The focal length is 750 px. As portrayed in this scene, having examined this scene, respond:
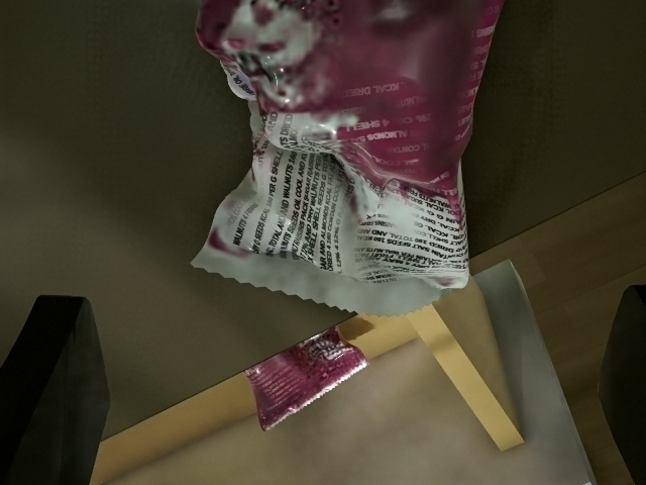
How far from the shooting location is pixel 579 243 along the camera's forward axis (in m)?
1.280

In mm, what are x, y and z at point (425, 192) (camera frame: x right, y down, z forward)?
(24, -12, 178)

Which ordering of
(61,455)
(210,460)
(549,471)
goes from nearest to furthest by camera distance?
1. (61,455)
2. (549,471)
3. (210,460)

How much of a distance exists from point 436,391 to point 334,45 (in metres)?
0.300

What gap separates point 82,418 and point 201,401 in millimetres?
408

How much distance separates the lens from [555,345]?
4.577ft

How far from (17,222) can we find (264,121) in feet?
0.316

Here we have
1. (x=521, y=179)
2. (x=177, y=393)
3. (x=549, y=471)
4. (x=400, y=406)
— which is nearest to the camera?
(x=521, y=179)

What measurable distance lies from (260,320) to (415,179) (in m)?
0.086

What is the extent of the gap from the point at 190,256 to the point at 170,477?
0.323 metres

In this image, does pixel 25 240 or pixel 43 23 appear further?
pixel 25 240

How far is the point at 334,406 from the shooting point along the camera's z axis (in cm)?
46.1

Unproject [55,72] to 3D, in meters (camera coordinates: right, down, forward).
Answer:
(-0.070, -0.044, 0.193)

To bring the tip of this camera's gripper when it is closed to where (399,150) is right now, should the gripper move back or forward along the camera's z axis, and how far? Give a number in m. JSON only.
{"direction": "forward", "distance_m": 0.040}

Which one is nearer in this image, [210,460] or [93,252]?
[93,252]

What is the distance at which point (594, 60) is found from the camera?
7.50 inches

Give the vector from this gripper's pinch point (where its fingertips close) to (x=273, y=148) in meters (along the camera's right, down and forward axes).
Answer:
(-0.017, -0.032, 0.055)

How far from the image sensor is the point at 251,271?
18.3 centimetres

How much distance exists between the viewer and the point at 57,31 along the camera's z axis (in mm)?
188

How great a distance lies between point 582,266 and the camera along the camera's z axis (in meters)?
1.305

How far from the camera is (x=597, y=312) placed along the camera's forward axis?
135.6 centimetres

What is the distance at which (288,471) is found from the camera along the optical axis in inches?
17.24

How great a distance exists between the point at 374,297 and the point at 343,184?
33 millimetres

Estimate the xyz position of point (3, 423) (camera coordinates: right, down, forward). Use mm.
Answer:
(-36, 20, 83)

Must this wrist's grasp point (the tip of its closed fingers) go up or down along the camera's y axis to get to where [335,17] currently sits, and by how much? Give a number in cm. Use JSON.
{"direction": "up", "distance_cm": 5.6}

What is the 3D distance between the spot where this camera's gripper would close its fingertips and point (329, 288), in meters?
0.066

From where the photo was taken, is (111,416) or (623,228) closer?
(111,416)
